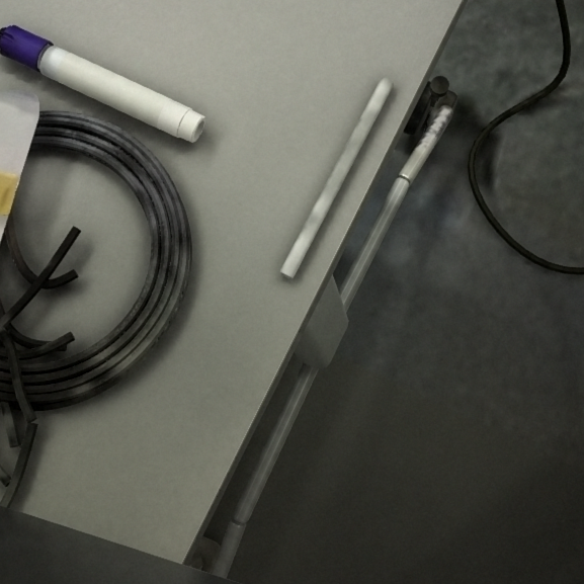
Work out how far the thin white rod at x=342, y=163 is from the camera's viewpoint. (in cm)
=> 53 centimetres.
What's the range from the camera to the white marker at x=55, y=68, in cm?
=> 53 centimetres.
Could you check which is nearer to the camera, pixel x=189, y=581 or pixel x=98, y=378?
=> Pixel x=189, y=581.
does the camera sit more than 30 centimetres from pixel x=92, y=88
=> Yes.
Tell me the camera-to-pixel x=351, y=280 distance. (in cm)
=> 110 centimetres.
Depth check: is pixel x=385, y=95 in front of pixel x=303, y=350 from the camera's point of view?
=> Yes.
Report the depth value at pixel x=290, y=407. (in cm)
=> 108 centimetres.
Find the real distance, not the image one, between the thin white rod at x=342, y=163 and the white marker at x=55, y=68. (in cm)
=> 17 centimetres.
